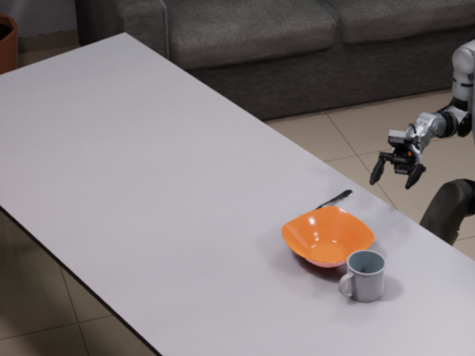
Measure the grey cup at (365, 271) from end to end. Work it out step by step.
Actual size ~ 11.7 cm
Edges: (356, 300), (373, 250)
Size in pixels = sqrt((373 - 356)**2 + (300 - 250)**2) = 53 px
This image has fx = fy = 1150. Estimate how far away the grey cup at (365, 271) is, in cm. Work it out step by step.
Distance from the camera = focal length * actual size / size in pixels = 1150 * 11.7 / 53 = 253.9 cm
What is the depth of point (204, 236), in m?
2.70
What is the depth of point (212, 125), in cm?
309.6
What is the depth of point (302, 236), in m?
2.66
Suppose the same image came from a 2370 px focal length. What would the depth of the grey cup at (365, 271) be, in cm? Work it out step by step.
Distance from the camera = focal length * actual size / size in pixels = 2370 * 11.7 / 53 = 523.2 cm
